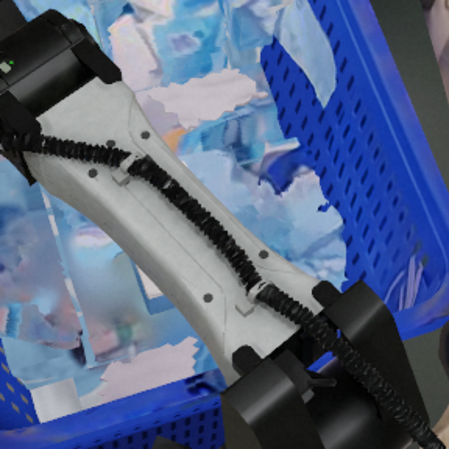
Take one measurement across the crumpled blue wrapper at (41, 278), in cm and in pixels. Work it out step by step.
Physical size ≈ 11.3 cm
Edge pixels: (41, 240), (41, 344)
Apparent size = 344 - 240 = 104 px
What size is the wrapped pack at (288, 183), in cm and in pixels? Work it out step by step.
Physical size ≈ 9.7 cm
Edge pixels: (276, 142), (299, 217)
Apparent size = sqrt((299 - 276)^2 + (217 - 142)^2) = 78 px
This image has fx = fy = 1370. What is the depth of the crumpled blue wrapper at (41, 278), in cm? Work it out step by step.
Depth = focal length * physical size / apparent size = 1370 * 11.3 / 104 = 148.9 cm
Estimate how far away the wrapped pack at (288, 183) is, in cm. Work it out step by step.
Depth = focal length * physical size / apparent size = 1370 * 9.7 / 78 = 170.4 cm
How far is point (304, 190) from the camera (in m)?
1.608
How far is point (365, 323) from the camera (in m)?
0.669
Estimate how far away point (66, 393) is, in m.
1.532
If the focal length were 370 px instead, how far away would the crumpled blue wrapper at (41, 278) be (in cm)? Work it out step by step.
Depth = focal length * physical size / apparent size = 370 * 11.3 / 104 = 40.2 cm
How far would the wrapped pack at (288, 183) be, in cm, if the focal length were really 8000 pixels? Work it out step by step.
Depth = focal length * physical size / apparent size = 8000 * 9.7 / 78 = 994.9 cm
